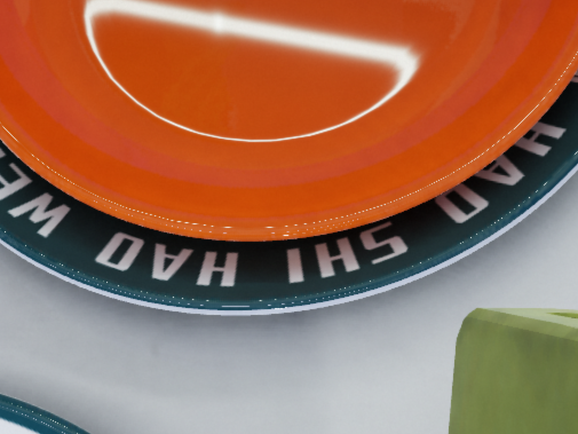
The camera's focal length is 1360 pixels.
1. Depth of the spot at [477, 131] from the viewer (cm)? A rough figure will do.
28 centimetres
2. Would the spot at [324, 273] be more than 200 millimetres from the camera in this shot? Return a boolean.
true
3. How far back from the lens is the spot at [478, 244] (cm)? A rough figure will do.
27 centimetres
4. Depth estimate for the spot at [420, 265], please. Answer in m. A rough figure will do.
0.27 metres
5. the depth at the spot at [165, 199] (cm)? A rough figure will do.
28 centimetres
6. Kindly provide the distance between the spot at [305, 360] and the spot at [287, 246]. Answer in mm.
25 millimetres
